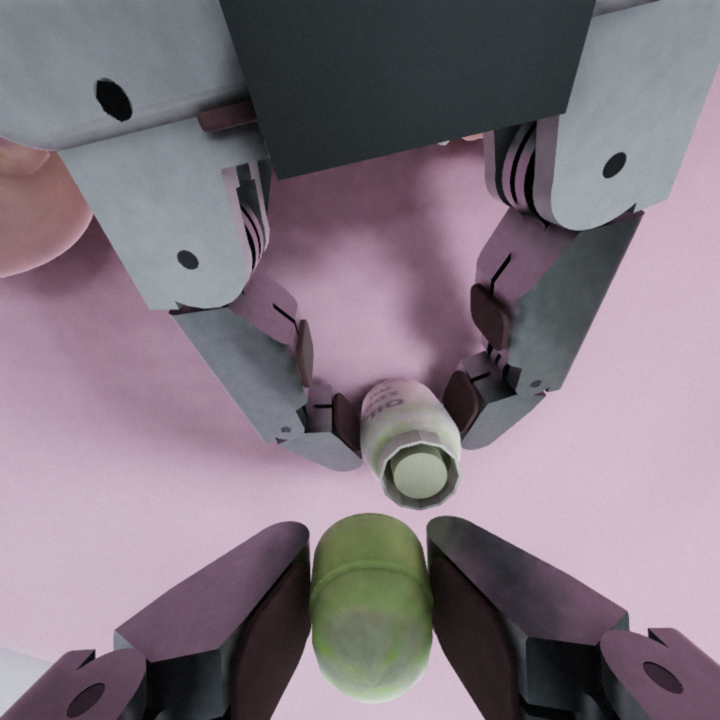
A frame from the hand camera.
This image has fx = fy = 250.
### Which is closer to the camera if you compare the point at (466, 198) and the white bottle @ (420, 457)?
The white bottle @ (420, 457).

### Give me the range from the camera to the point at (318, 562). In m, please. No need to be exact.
Around 0.09 m.

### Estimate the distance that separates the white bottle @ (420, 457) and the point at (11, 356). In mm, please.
Around 291 mm.

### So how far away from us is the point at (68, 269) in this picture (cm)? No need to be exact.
Around 16 cm.

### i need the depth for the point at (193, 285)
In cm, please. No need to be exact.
Around 7 cm.

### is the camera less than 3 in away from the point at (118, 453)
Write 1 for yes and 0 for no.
0

